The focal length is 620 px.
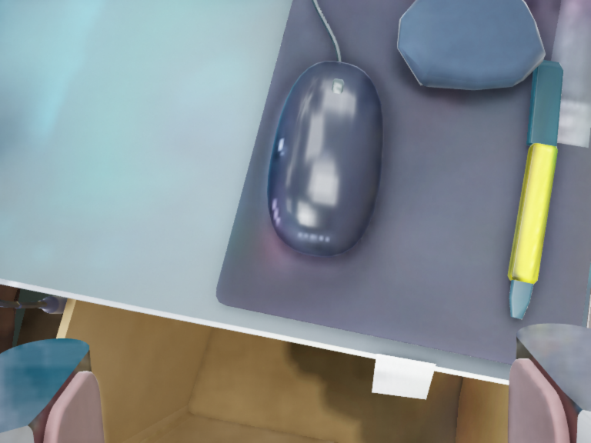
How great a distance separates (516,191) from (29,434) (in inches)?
11.50

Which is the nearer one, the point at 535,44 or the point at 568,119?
the point at 535,44

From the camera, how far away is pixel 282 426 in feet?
3.311

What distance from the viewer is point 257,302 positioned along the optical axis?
33.0 cm

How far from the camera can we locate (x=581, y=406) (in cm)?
10.9

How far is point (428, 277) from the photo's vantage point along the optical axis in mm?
333

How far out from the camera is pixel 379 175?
32.3 cm

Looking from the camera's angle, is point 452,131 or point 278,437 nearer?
point 452,131

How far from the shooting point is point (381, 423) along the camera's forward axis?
1.009m

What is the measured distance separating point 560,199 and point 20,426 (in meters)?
0.306

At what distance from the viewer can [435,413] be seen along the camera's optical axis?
3.319ft

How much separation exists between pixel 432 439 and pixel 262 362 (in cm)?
30.3

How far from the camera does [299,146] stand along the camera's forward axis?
31.1cm

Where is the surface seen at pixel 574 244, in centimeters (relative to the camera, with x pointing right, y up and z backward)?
(15.2, -1.3, -33.5)

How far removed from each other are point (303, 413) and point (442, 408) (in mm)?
228

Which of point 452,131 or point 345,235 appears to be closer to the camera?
point 345,235

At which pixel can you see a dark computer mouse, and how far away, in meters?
(331, 197), 0.304 meters

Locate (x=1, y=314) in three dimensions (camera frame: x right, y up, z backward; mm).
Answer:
(-482, -152, -1013)
